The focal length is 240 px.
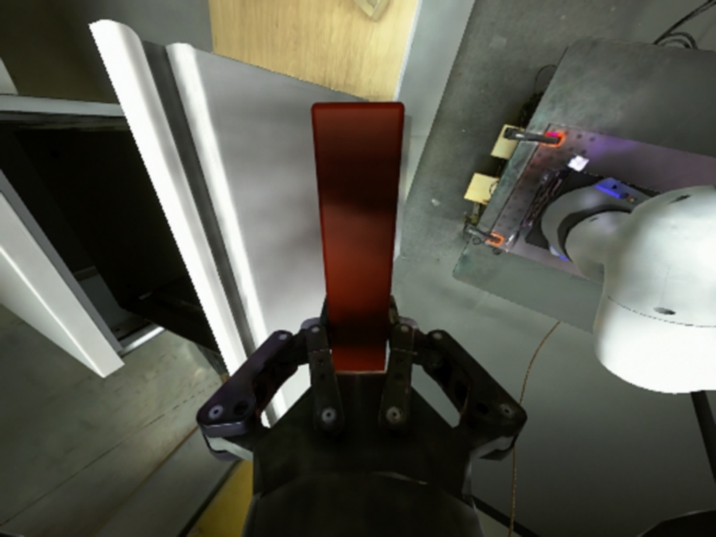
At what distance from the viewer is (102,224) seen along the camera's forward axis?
436mm

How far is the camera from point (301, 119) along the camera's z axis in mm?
224

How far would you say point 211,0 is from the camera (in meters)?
0.708

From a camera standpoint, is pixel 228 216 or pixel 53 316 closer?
pixel 228 216

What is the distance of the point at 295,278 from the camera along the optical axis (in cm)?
26.6

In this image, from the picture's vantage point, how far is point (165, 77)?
0.139m

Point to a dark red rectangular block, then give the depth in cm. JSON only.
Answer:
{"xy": [364, 266], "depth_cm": 13.5}

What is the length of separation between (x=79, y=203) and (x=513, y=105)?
5.323ft

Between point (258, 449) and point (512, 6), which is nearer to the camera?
point (258, 449)

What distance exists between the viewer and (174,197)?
0.142 meters

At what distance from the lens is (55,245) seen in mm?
612

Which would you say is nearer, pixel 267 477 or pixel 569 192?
pixel 267 477

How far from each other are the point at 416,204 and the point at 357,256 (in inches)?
61.99

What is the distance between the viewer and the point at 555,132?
0.531m

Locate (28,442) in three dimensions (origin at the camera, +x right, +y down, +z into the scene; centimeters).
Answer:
(-139.0, 73.5, 100.8)

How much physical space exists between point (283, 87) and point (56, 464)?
78.32 inches

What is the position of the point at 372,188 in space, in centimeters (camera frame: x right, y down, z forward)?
(0.7, -3.8, 11.4)

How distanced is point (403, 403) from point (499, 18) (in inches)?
64.94
